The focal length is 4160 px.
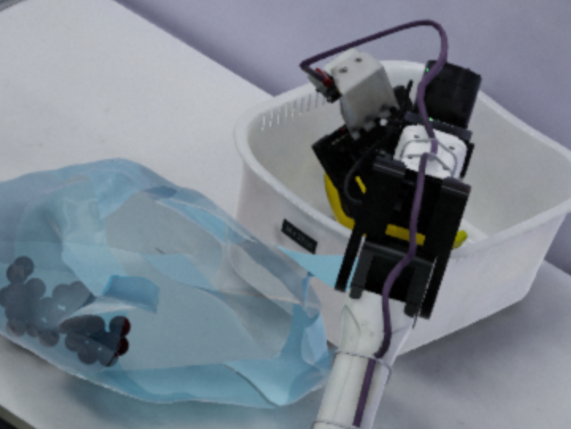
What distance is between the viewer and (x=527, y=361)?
4.19m

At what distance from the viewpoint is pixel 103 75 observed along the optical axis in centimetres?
445.6

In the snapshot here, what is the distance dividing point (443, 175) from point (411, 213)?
8.3cm

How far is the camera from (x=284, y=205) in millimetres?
4088

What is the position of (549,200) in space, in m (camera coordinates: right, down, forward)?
(0.272, -0.014, 4.271)

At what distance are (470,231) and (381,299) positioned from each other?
65.3 centimetres

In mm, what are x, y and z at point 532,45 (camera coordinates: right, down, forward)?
(255, -175, 4295)

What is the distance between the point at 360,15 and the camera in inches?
173.68

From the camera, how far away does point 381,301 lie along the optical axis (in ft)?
12.15

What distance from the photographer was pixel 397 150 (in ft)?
12.84

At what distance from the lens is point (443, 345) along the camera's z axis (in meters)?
4.17

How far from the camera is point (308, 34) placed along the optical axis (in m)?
4.46

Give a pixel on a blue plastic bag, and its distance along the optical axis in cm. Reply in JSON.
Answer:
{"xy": [119, 247], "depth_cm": 414.9}
